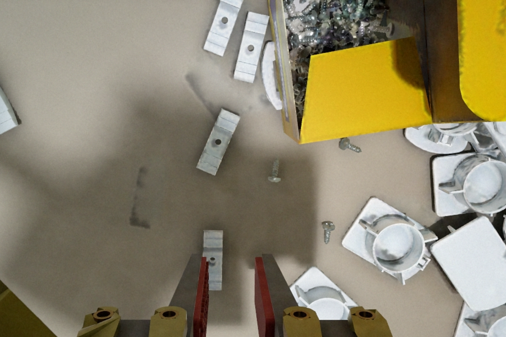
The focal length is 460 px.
Estimate the left/right move needed to align the gripper with the white clip at pixel (244, 67). Use meters.

right 0.006 m

Estimate the left/right move needed to align the gripper with the surface at (220, 241). Use meters.

left 0.005 m

Estimate the left/right move needed to align the gripper with the surface at (245, 175). Use meters.

right 0.007 m

